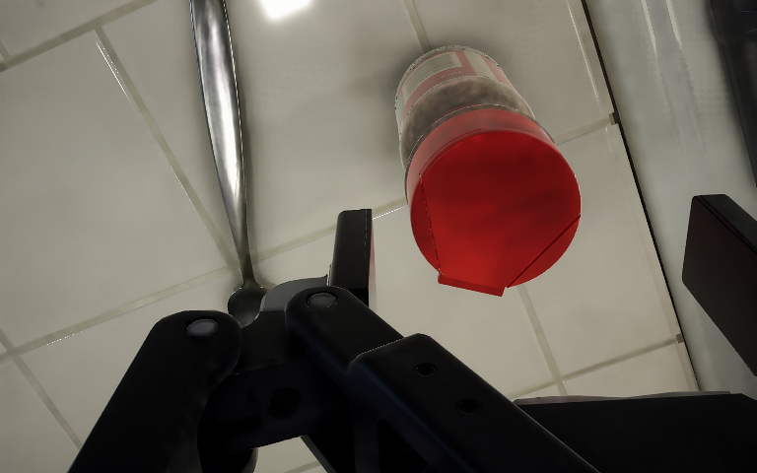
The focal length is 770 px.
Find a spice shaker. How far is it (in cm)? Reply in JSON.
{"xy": [473, 145], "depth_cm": 18.7}
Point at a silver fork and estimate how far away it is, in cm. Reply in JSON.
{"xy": [227, 141], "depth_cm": 29.7}
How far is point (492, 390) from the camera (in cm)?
9.3
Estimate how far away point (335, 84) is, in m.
0.297
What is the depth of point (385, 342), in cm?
11.0
